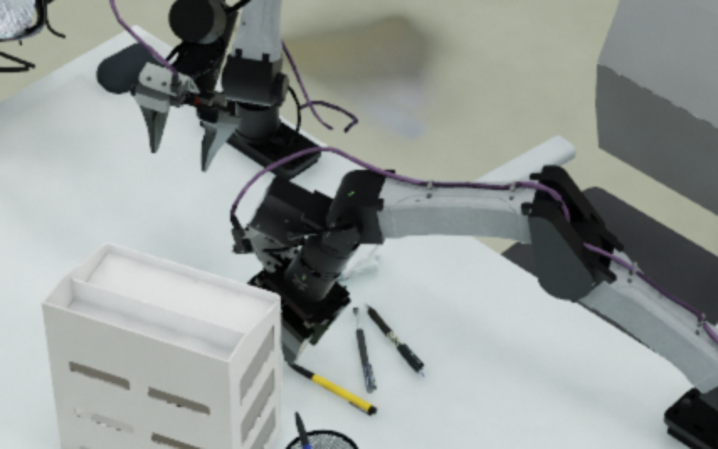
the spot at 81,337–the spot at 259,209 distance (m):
0.26
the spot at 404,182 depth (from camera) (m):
2.04
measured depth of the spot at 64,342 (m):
2.01
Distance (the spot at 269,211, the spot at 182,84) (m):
0.19
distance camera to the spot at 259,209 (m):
2.08
